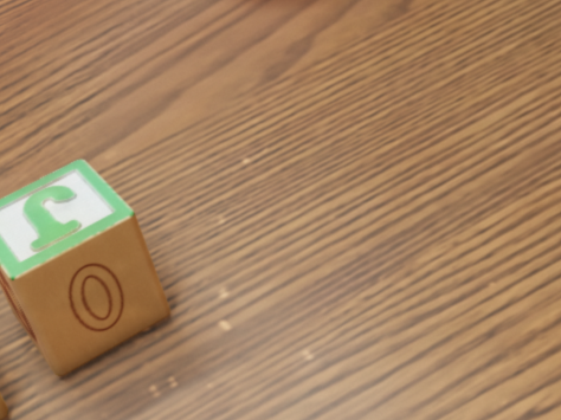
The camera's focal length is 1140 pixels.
Prompt: Distance of the surface at (x=70, y=139) from the lens?
Response: 0.330 m

Prompt: Give me the depth of the cube located at (x=55, y=254).
Response: 0.237 m

Prompt: Depth estimate for the surface at (x=419, y=10), please.
Response: 0.345 m

